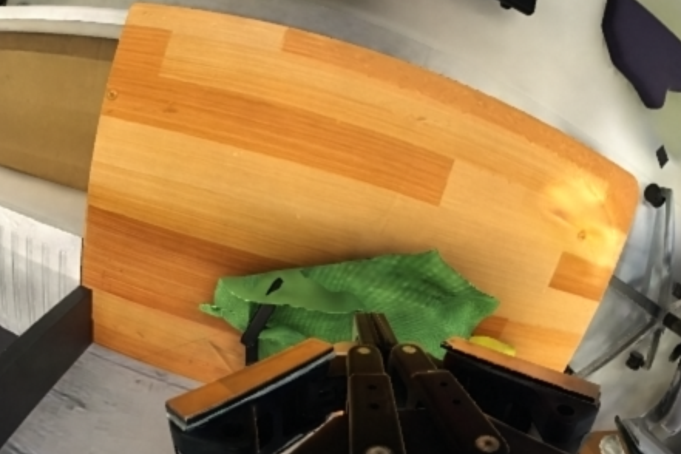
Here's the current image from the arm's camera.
Question: how do i move the hand so it points straight at the spot at (x=484, y=187), left/right and up/down
Answer in a sentence.
Answer: Along its own axes, the gripper should go toward the spot at (x=484, y=187) by 0.082 metres to the right and 0.066 metres up.

Question: how do i move the hand so it points straight at the spot at (x=465, y=328), left/right and up/down
Answer in a sentence.
Answer: Along its own axes, the gripper should go toward the spot at (x=465, y=328) by 0.065 metres to the right and 0.016 metres down.

Question: how do i move the hand so it points straight at the spot at (x=190, y=224), left/right and up/down
Answer in a sentence.
Answer: Along its own axes, the gripper should go toward the spot at (x=190, y=224) by 0.101 metres to the left and 0.043 metres up.

Question: Would the hand remain short of the spot at (x=190, y=224) following a 0.1 metres forward move along its axis?
Answer: nope

Question: Where along the depth axis is the spot at (x=465, y=328), counting from the camera? Answer in a sentence.
Answer: Relative to the camera, the spot at (x=465, y=328) sits at a depth of 0.203 metres.

